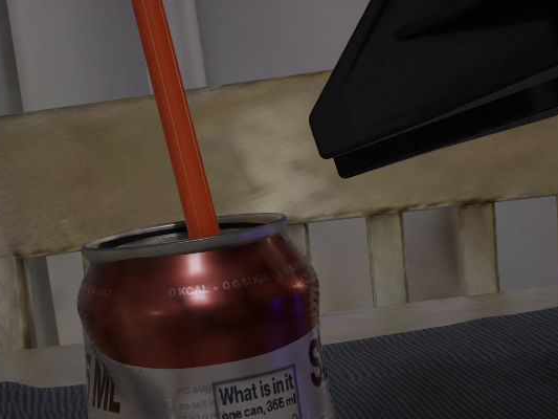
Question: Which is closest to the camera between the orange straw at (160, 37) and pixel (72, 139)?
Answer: orange straw at (160, 37)

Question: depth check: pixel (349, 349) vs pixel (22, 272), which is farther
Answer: pixel (22, 272)

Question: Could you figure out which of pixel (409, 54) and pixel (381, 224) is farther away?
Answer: pixel (381, 224)

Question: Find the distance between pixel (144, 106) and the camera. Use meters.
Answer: 1.39

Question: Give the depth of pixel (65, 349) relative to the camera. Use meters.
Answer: 1.24

